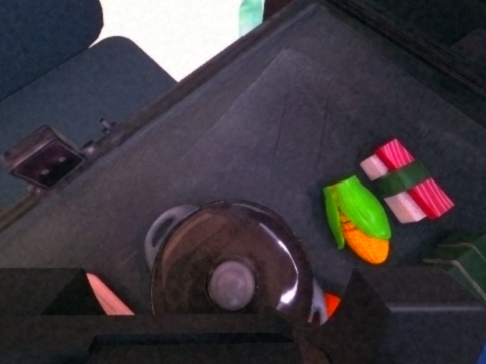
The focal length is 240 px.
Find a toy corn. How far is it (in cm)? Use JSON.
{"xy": [360, 199], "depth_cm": 20.5}
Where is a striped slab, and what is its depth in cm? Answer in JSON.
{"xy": [434, 209], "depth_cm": 21.2}
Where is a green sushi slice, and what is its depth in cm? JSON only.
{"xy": [466, 259], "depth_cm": 19.4}
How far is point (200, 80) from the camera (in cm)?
30.2
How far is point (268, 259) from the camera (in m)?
0.163
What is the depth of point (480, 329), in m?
0.041
